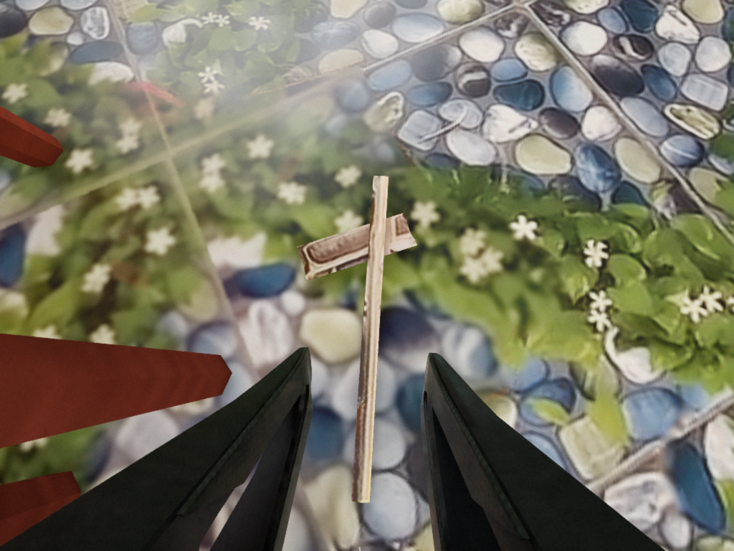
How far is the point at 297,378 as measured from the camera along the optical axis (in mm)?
79

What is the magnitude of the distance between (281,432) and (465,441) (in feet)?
0.18

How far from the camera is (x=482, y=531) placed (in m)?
0.07

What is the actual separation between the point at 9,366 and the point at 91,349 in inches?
1.21

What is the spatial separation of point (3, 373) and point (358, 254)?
0.602 ft

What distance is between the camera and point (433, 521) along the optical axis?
72 mm

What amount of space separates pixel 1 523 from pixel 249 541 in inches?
8.41

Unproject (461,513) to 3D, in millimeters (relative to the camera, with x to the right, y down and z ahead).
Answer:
(24, 60, 69)

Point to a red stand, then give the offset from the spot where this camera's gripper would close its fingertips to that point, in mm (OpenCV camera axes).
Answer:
(59, 391), offset (-121, 14, 13)

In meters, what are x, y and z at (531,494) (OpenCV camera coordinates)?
(0.024, 0.032, 0.041)

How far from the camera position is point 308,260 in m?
0.23

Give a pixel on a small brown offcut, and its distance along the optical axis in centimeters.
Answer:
(334,251), 22.8 centimeters

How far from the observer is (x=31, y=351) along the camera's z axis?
4.25 inches

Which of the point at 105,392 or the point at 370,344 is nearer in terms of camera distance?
the point at 105,392

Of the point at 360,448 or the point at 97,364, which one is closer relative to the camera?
the point at 97,364

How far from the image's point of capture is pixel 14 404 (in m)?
0.10

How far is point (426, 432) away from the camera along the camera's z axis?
0.269 ft

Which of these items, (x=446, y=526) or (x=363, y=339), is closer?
(x=446, y=526)

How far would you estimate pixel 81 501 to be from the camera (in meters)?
0.04
